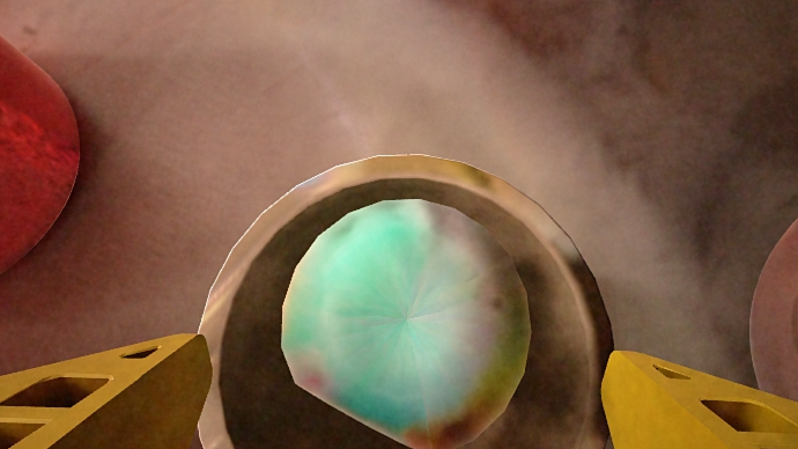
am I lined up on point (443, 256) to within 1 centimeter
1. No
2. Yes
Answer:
1.
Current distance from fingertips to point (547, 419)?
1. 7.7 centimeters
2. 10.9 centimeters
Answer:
1.
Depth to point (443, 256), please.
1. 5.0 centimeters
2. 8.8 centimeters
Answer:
2.
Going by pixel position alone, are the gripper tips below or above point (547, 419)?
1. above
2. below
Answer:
1.
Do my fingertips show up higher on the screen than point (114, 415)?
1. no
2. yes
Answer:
2.
